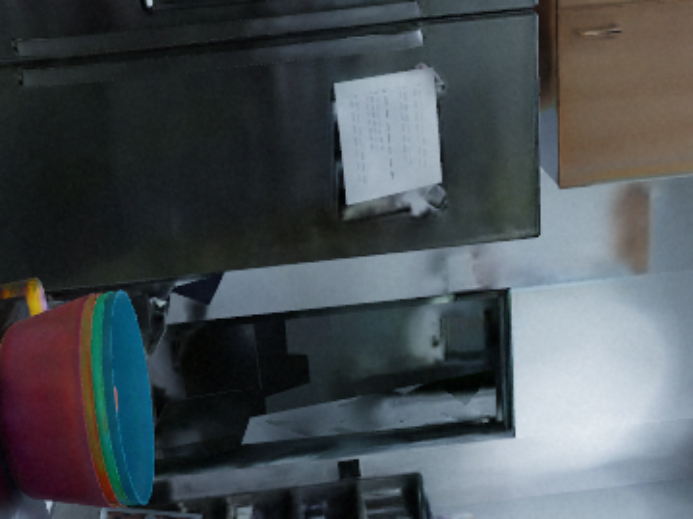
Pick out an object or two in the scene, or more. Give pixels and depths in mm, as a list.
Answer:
- orange bowl [91, 442]: 589 mm
- teal bowl [136, 408]: 705 mm

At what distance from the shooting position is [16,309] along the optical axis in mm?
678

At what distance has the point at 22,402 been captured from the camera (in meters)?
0.594

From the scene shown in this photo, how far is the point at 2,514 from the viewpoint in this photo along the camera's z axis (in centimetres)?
59.1

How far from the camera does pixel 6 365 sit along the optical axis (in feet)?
1.981

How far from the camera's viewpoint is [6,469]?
608 millimetres

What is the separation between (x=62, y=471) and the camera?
1.964ft
